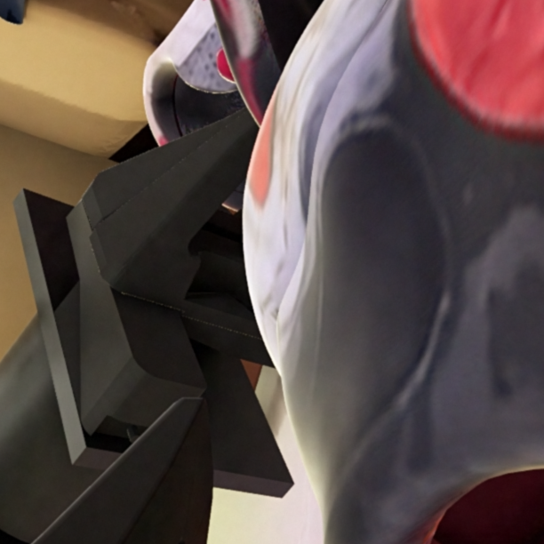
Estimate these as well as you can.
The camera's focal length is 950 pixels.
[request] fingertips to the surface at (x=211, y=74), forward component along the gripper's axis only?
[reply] ~204 mm.
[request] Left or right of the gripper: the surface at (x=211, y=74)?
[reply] Left.
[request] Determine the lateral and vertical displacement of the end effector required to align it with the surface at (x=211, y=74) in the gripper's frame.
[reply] Left 58 mm; down 45 mm.
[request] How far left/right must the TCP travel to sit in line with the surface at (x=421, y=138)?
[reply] Right 4 mm.
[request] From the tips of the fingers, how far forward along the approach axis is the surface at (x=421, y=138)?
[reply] ~7 mm.
